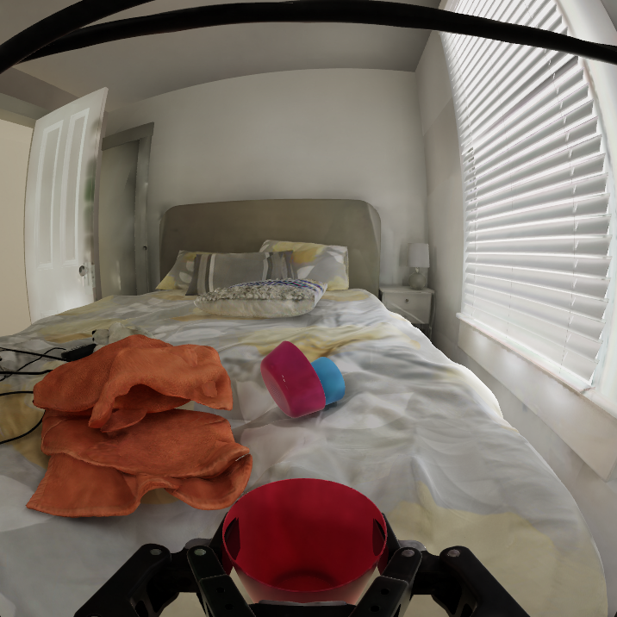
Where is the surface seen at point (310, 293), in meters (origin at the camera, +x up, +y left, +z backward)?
(0.054, -0.008, -1.081)

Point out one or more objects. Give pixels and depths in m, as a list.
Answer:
- orange cloth [142, 446]: 0.298 m
- red cup [314, 545]: 0.154 m
- magenta bowl [286, 373]: 0.396 m

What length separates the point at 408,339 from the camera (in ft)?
2.496

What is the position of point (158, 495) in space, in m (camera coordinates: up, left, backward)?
(-0.215, 0.173, -0.275)

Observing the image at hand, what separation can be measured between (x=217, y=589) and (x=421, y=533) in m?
0.195

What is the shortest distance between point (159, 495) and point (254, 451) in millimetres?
153

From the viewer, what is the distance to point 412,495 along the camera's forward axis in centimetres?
21.6

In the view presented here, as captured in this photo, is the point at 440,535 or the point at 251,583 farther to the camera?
the point at 440,535

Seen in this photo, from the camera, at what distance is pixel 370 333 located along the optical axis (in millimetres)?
787

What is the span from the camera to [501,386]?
105.5 cm

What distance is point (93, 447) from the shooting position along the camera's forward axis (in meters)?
0.259

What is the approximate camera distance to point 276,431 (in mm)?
405

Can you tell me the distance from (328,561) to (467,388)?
0.401 metres

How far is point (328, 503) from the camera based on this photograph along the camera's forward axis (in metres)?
0.151

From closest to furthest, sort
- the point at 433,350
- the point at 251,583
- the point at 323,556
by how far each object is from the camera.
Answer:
the point at 251,583
the point at 323,556
the point at 433,350

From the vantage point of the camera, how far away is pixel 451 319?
170.5 centimetres

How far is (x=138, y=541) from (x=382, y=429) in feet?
1.027

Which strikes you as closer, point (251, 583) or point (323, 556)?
point (251, 583)
